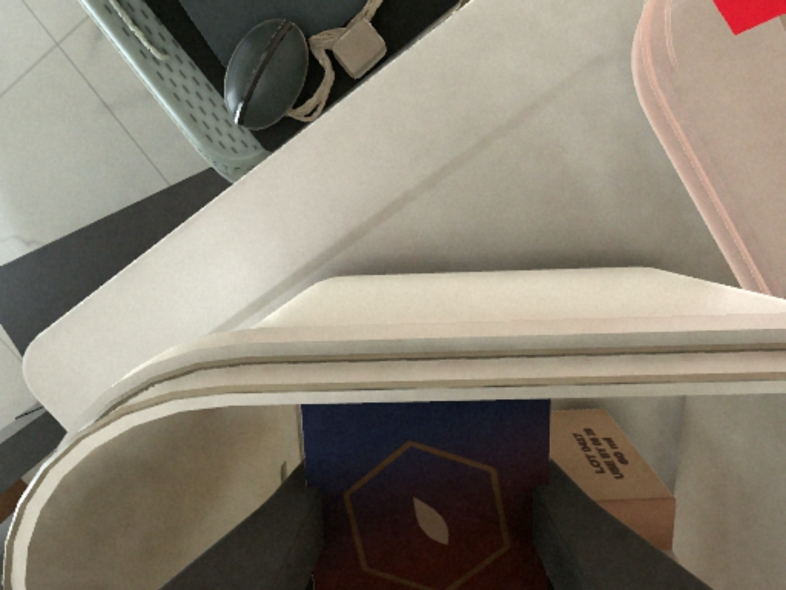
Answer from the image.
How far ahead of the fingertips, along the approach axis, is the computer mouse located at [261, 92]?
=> 14.9 inches in the pointing direction.
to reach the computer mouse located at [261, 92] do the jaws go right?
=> No.
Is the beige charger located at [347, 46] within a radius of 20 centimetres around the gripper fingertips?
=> No.
